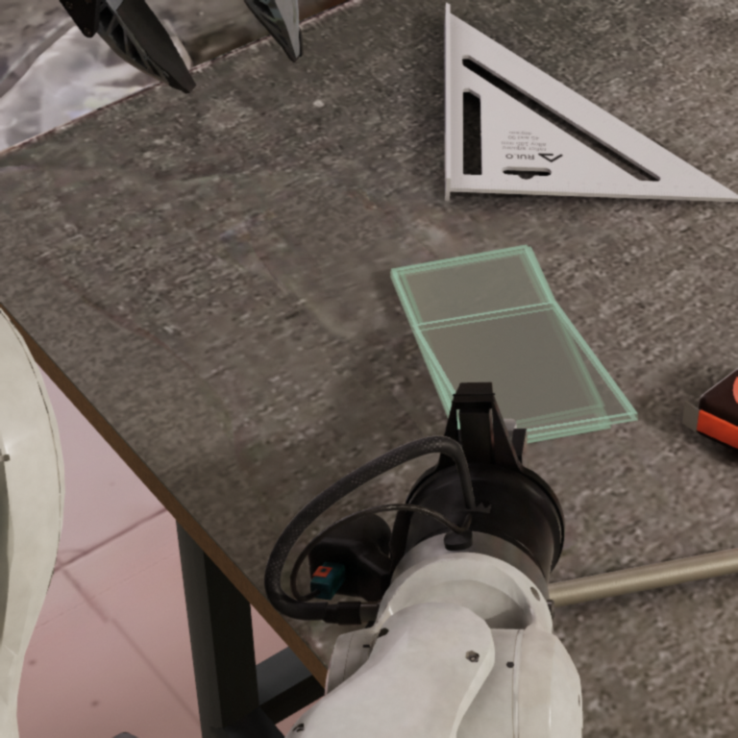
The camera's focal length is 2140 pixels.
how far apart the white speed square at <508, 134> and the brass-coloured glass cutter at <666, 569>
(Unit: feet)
~1.3 feet
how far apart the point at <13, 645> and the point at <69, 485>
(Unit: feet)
~5.3 feet
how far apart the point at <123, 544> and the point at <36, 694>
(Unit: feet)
~0.7 feet
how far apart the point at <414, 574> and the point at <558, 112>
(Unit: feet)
~1.8 feet
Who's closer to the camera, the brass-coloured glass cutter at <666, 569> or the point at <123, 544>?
the brass-coloured glass cutter at <666, 569>
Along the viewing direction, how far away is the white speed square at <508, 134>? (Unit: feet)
~4.7 feet
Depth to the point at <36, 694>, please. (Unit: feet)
~6.8 feet
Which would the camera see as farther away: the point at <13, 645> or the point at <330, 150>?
the point at <330, 150>
